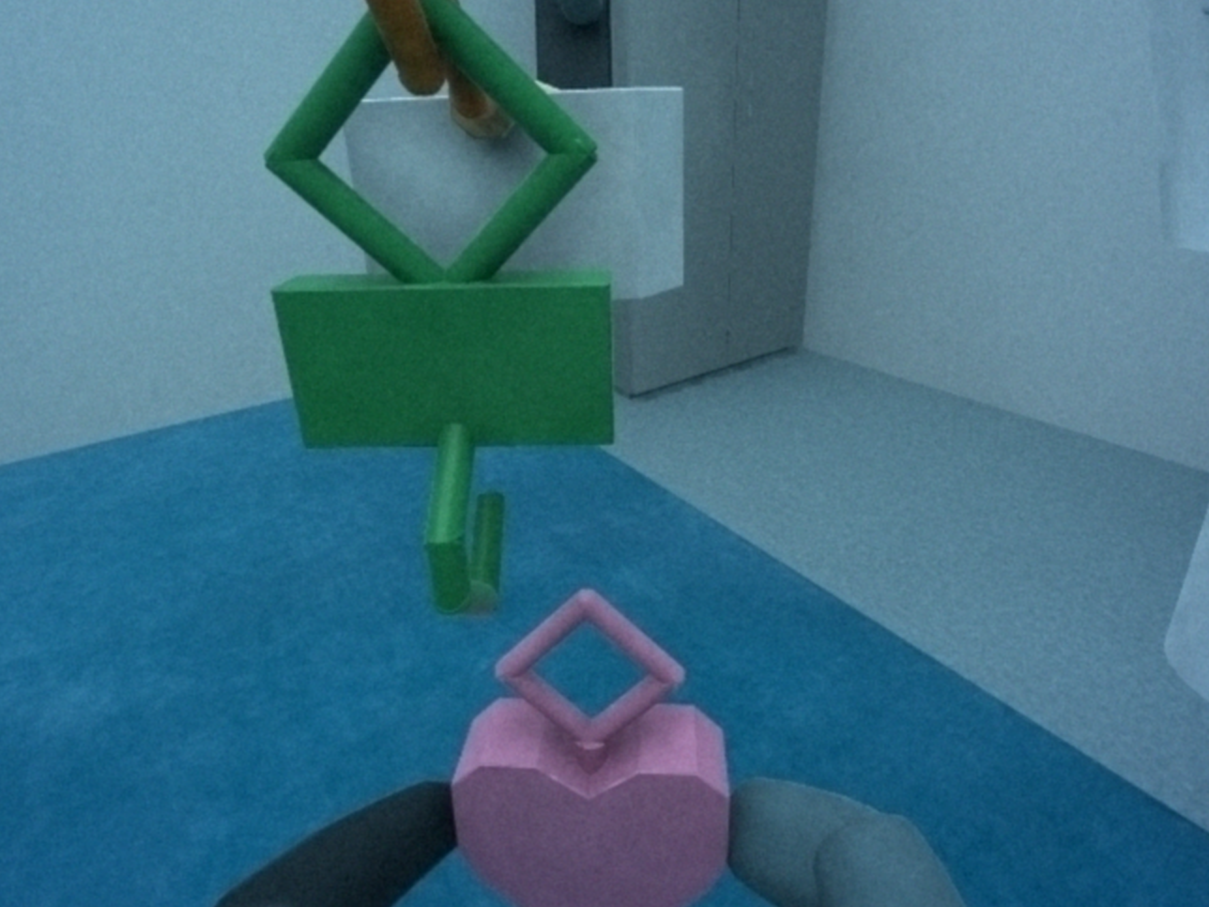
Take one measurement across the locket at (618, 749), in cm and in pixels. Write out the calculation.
True span ≈ 4.3 cm
Edges: (463, 749), (724, 749)
Span in the image = 724 - 463 = 261 px
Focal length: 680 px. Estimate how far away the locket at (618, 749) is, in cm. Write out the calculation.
Distance = focal length * true span / span in the image = 680 * 4.3 / 261 = 11.2 cm
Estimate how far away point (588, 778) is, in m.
0.110
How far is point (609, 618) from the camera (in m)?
0.104
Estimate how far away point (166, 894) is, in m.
0.236
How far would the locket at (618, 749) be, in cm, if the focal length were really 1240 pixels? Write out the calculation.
Distance = focal length * true span / span in the image = 1240 * 4.3 / 261 = 20.4 cm
